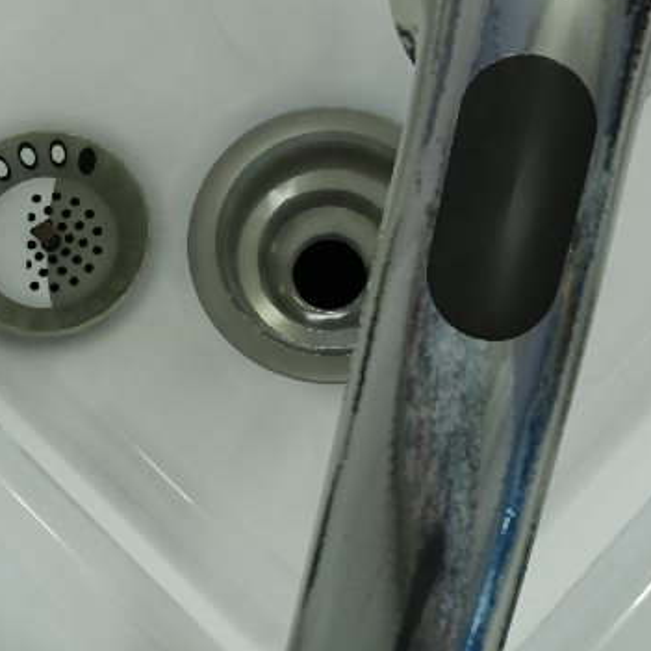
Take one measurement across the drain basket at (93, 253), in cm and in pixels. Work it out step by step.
Real span ≈ 8.4 cm
Edge pixels: (43, 129), (43, 337)
Span in the image = 337 - 129 = 208 px
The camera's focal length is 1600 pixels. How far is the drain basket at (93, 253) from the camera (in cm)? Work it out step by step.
Depth = focal length · real span / span in the image = 1600 · 8.4 / 208 = 64.6 cm
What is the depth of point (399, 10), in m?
0.268
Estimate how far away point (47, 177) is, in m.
0.647
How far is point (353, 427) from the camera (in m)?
0.228
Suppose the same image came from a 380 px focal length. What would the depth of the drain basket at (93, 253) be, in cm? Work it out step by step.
Depth = focal length · real span / span in the image = 380 · 8.4 / 208 = 15.3 cm
